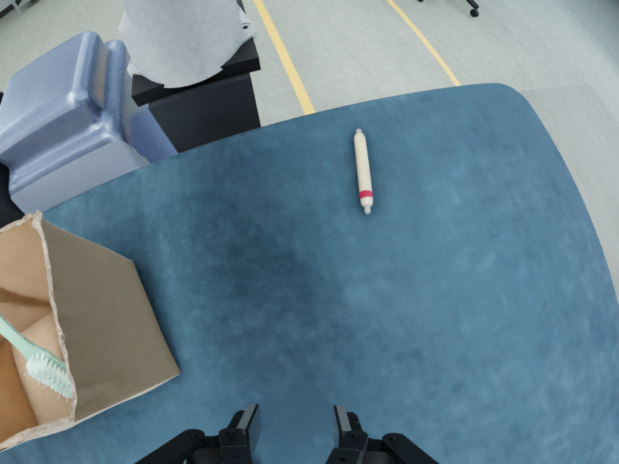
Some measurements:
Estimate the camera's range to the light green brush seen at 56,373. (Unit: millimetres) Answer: 207 mm
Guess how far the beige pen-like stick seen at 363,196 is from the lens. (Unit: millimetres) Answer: 305 mm
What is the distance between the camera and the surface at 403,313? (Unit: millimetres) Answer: 283 mm
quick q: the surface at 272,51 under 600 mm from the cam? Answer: no
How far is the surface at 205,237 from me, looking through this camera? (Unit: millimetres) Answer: 303 mm
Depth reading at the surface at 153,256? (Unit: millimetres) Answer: 297 mm
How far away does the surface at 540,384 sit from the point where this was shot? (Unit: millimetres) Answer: 257 mm
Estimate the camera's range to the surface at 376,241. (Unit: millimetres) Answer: 303 mm
